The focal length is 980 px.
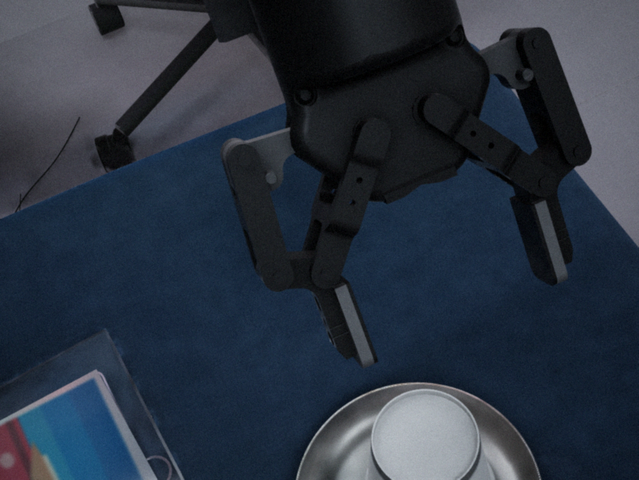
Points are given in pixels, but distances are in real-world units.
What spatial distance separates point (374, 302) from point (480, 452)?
0.162 meters

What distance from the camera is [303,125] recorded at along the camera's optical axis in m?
0.371

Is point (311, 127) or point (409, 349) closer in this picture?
point (311, 127)

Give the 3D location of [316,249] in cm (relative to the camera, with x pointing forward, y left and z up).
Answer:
(38.3, 0.1, -0.4)

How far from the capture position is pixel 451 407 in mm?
493

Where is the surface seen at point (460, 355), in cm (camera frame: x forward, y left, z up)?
(59.4, -8.6, -7.0)

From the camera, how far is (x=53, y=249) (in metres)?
0.675

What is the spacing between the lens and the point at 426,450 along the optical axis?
0.482 m

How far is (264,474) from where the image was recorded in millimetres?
567

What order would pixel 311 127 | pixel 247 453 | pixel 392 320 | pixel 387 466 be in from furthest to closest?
pixel 392 320, pixel 247 453, pixel 387 466, pixel 311 127

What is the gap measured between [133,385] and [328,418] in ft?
0.407

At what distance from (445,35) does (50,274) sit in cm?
39.5

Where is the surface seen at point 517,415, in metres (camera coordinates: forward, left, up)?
(0.568, -0.115, -0.102)

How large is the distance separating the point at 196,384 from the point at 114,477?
7.4cm

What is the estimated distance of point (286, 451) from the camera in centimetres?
57.3

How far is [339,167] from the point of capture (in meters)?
0.376

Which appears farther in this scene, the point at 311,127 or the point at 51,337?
the point at 51,337

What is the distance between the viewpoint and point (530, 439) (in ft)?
1.835

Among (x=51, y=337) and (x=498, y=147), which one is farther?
(x=51, y=337)

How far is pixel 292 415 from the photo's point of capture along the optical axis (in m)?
0.585

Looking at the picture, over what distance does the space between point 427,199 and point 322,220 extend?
28.7 centimetres

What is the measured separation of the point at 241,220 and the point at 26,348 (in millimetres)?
303

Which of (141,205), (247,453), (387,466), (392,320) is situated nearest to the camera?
(387,466)
